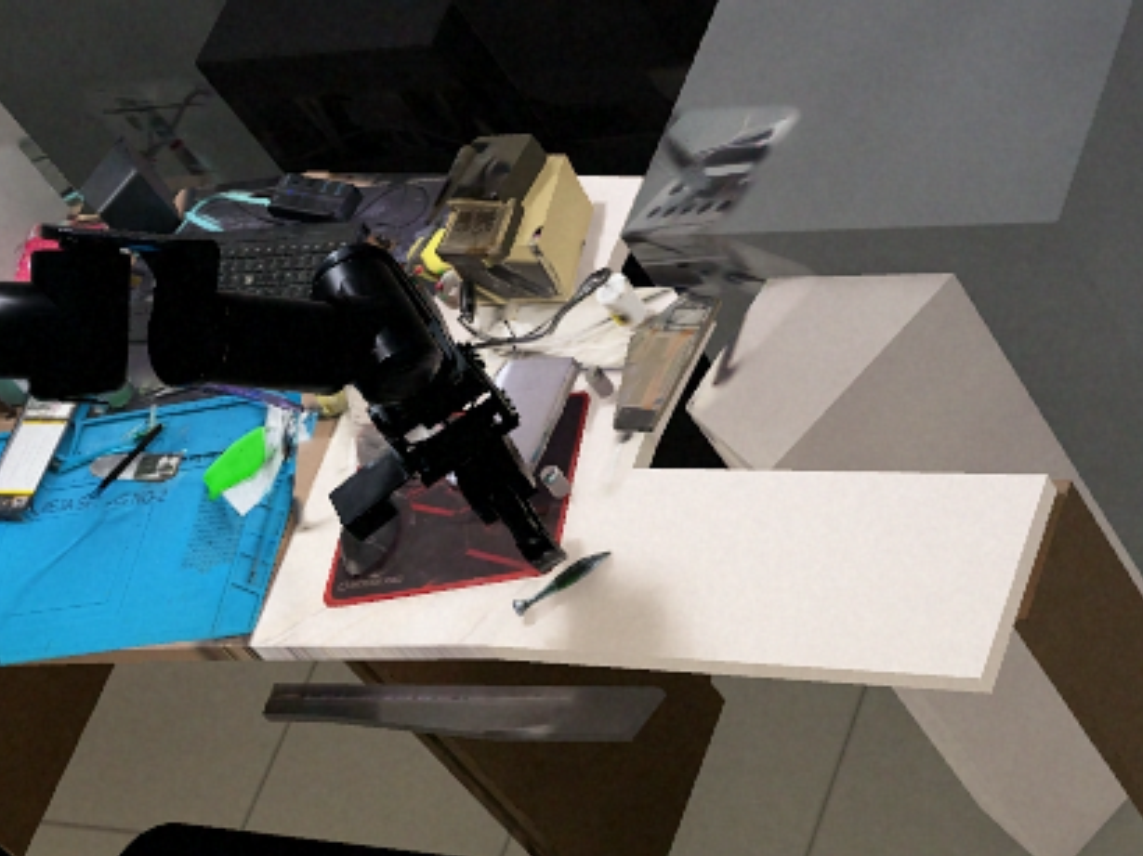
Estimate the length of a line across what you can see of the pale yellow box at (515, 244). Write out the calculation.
True size ≈ 16.6 cm
Endpoints: (490, 136), (529, 303)
Size in pixels = √((529 - 490)² + (303 - 136)²) = 171 px
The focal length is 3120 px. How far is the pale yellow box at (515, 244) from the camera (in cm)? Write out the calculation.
Depth = focal length · true size / size in pixels = 3120 · 16.6 / 171 = 302.9 cm
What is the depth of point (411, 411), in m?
2.585
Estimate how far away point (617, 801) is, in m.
3.449
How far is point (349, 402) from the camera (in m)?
3.068
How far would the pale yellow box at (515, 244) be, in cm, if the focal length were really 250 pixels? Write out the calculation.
Depth = focal length · true size / size in pixels = 250 · 16.6 / 171 = 24.3 cm
